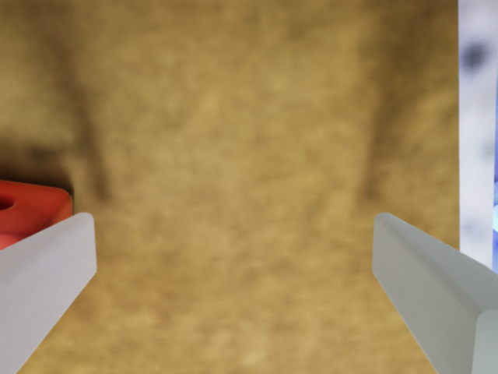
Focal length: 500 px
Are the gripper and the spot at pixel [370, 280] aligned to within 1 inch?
No.
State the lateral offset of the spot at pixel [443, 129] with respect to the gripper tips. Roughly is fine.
6 centimetres to the right.
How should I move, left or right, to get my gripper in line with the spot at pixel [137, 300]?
Left.
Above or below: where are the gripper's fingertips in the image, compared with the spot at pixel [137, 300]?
Above.
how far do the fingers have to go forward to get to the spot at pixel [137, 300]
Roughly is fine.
Around 3 centimetres.
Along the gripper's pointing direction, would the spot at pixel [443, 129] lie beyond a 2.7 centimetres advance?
No.
